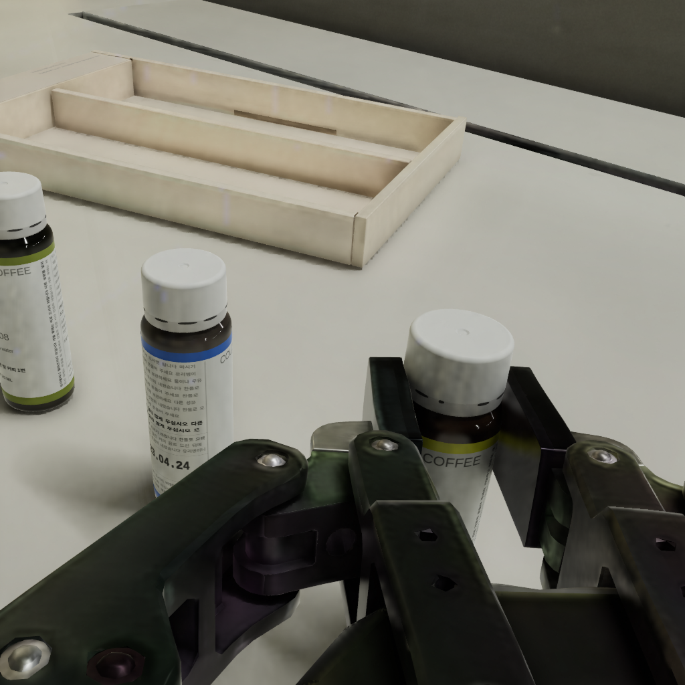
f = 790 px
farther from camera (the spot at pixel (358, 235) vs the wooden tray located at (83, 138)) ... wooden tray located at (83, 138)
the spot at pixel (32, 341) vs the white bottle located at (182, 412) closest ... white bottle located at (182, 412)
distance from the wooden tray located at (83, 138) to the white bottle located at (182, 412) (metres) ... 0.347
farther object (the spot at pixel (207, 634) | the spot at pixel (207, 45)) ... spot at pixel (207, 45)
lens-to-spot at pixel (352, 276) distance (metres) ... 0.368
